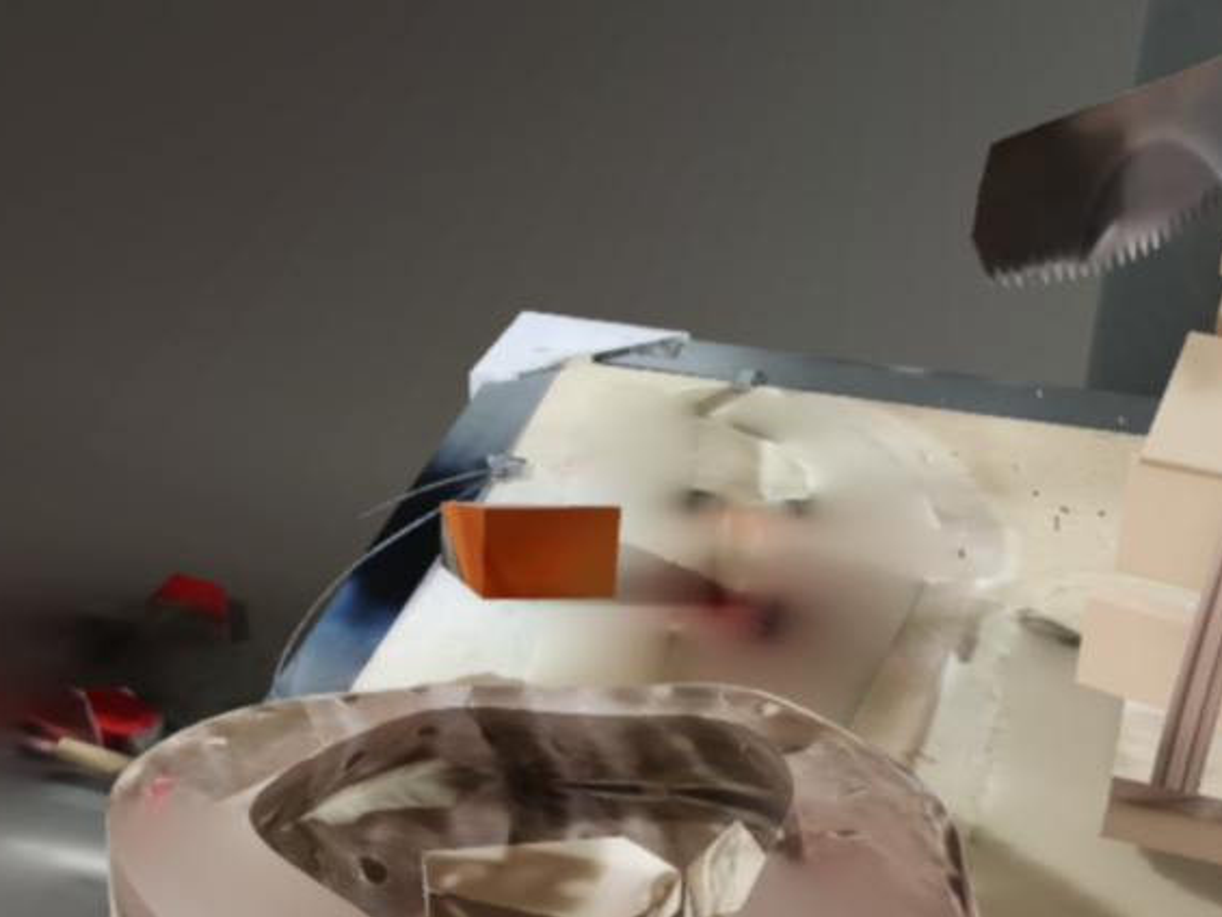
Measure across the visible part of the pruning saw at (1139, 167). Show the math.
Physical size: about 5.6 cm
Opposite edges: (1114, 97), (1167, 240)
Size in pixels = sqrt((1167 - 1114)^2 + (240 - 97)^2) = 153 px
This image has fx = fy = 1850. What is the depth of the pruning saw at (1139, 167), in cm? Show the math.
Distance = focal length * physical size / size in pixels = 1850 * 5.6 / 153 = 67.7 cm
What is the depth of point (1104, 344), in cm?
109.9
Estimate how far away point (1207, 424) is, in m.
0.619
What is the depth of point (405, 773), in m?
0.740
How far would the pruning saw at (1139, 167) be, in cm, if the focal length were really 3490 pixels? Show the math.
Distance = focal length * physical size / size in pixels = 3490 * 5.6 / 153 = 127.7 cm
